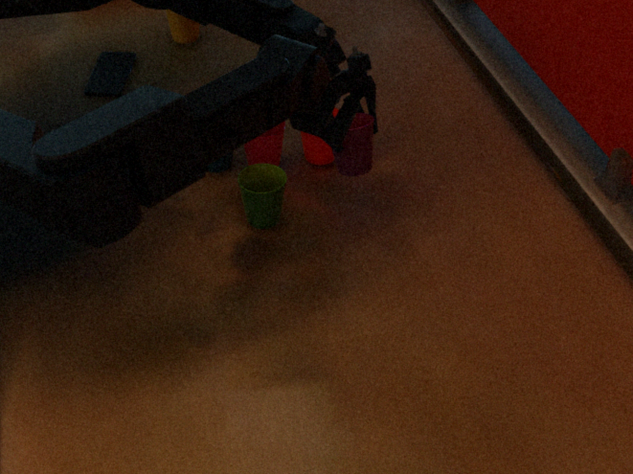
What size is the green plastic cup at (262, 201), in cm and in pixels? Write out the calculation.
Real size ≈ 10.2 cm
Edge pixels: (262, 163), (262, 228)
Apparent size = 228 - 163 = 65 px
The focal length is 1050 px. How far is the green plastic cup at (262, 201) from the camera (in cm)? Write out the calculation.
Depth = focal length × real size / apparent size = 1050 × 10.2 / 65 = 164.8 cm
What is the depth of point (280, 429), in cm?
131.8
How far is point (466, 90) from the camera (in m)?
1.97
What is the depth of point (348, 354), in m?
1.42
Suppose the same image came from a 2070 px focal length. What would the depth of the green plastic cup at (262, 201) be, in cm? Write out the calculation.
Depth = focal length × real size / apparent size = 2070 × 10.2 / 65 = 324.8 cm
